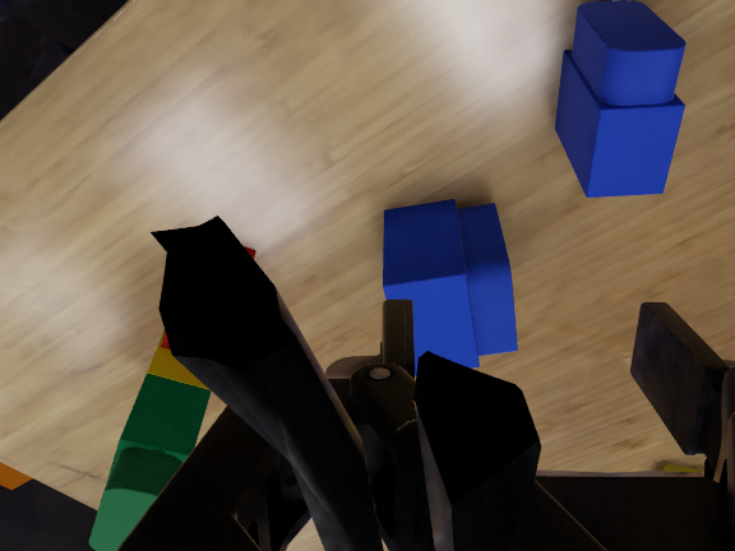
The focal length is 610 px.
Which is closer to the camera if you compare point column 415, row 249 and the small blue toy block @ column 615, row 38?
The small blue toy block @ column 615, row 38 is closest.
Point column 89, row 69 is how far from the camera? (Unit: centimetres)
Close to 28.3 cm.
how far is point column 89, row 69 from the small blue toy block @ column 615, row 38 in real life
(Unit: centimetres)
Around 22.5 cm, point to point.
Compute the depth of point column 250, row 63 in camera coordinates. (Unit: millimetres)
About 278 mm from the camera.
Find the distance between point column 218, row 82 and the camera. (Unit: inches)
The depth is 11.2 in.
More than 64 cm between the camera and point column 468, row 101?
no
